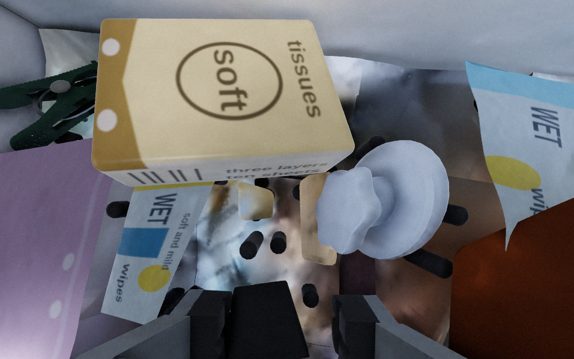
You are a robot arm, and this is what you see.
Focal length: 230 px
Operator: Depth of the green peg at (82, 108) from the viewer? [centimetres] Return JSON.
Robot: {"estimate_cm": 8.9}
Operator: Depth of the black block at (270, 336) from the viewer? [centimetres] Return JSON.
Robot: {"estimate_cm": 7.2}
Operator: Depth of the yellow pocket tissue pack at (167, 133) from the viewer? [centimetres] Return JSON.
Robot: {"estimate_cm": 6.1}
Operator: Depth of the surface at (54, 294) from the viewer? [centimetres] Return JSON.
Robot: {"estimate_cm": 7.5}
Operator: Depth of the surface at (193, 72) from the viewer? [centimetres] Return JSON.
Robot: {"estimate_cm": 6.8}
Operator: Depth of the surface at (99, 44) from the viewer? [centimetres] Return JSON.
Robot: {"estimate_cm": 6.8}
